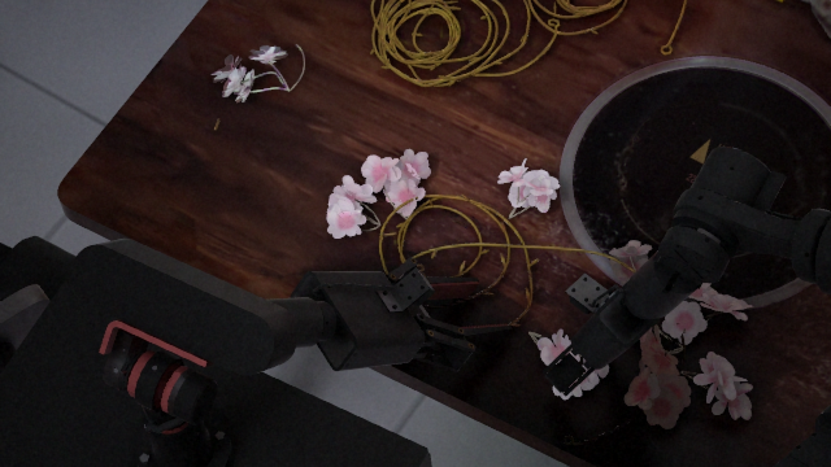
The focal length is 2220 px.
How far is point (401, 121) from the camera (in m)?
2.38
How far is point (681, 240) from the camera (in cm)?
182.3
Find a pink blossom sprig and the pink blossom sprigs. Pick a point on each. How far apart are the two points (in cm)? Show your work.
Pink blossom sprig: pixel (394, 177), depth ~ 231.6 cm
Pink blossom sprigs: pixel (529, 186), depth ~ 228.1 cm
Offset in the image plane ~ 14.0 cm
Depth offset = 231.6 - 228.1 = 3.5 cm
Distance = sqrt(offset in the image plane**2 + depth offset**2) = sqrt(14.0**2 + 3.5**2) = 14.4 cm
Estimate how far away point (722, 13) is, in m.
2.42
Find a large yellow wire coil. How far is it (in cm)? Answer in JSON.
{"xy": [384, 12], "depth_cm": 244.2}
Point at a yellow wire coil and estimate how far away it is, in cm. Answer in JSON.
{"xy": [577, 13], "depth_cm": 241.9}
